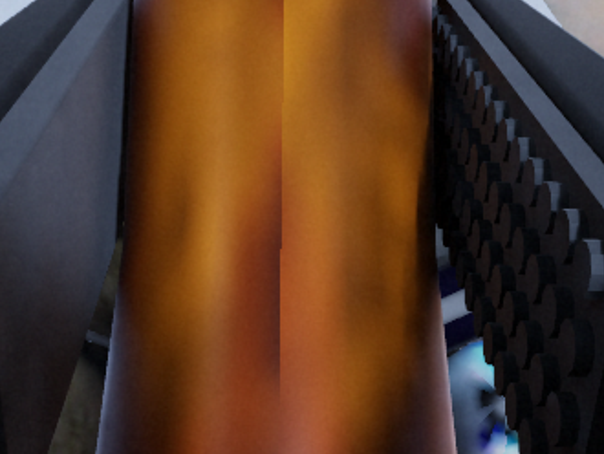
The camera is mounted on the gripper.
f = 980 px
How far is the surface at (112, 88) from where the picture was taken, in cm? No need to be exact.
Around 9 cm

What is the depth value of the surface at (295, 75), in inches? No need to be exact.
Around 3 in

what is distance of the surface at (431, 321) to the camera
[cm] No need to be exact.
Around 8 cm

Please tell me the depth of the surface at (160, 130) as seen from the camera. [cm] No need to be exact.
Around 8 cm

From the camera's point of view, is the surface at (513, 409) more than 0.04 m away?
Yes

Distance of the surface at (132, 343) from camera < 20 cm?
Yes

